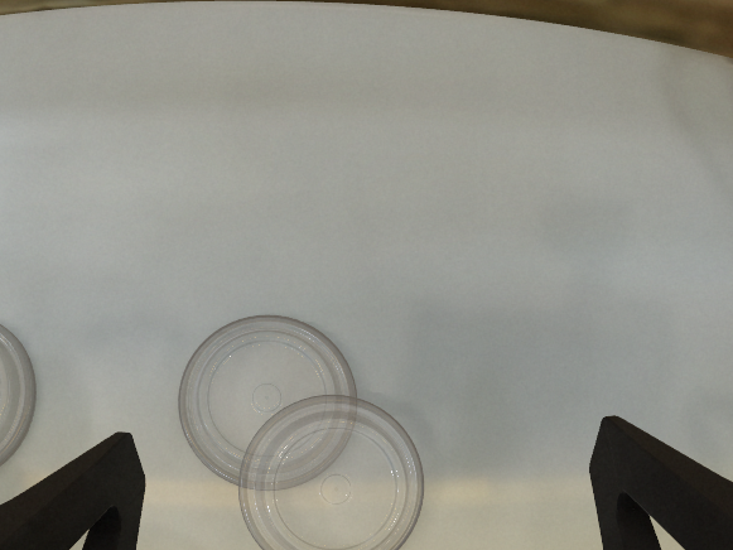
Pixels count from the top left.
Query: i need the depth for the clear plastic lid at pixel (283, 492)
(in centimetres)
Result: 28.3 centimetres
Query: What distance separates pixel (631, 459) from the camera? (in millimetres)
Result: 94 millimetres
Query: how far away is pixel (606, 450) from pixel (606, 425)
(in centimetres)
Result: 0.5 centimetres
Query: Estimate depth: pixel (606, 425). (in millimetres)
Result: 106 millimetres
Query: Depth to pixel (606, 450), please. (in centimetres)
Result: 10.5 centimetres
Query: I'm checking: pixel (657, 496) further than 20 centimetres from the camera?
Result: no
